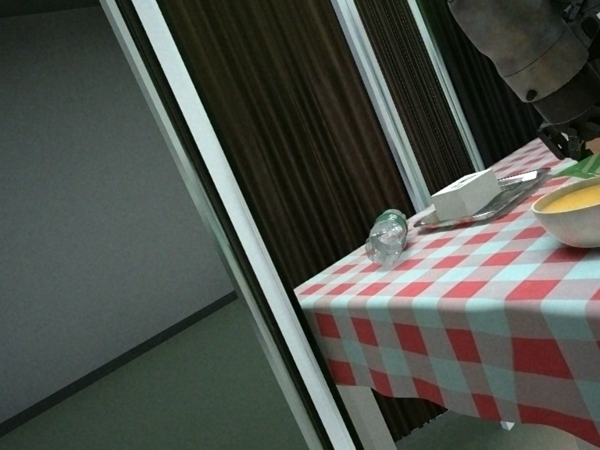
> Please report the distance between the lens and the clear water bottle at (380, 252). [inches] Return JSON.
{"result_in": 30.6}
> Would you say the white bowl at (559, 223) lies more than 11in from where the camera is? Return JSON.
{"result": true}
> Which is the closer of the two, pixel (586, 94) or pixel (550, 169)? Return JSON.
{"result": "pixel (586, 94)"}
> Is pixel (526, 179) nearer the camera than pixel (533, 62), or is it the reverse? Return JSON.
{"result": "pixel (533, 62)"}
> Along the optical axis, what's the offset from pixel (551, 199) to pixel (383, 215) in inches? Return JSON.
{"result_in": 11.3}
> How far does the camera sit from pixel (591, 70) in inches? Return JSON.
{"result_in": 21.5}
